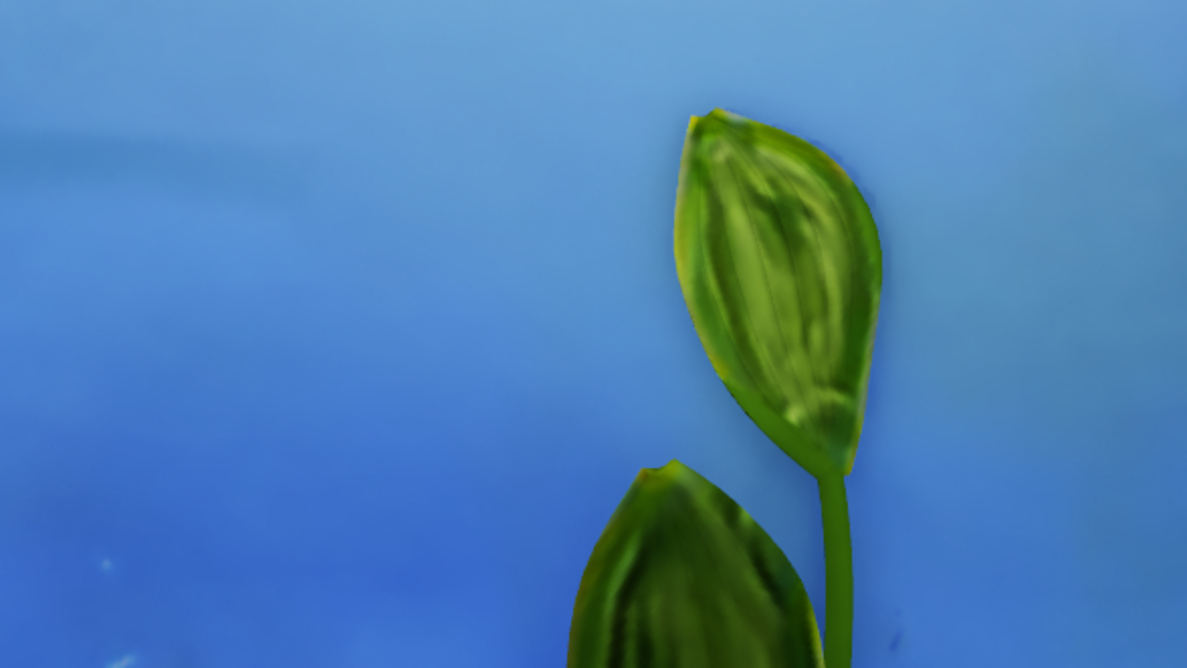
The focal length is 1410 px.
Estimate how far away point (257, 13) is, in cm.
31.2
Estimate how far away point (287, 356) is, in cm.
29.5
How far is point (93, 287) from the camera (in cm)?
30.0
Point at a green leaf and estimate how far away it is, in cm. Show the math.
Location: (665, 658)
Endpoints: (567, 662), (823, 657)
Size in the image = sqrt((823 - 567)^2 + (662 - 657)^2) = 256 px
True size ≈ 4.1 cm
Depth = focal length * true size / size in the image = 1410 * 4.1 / 256 = 22.6 cm
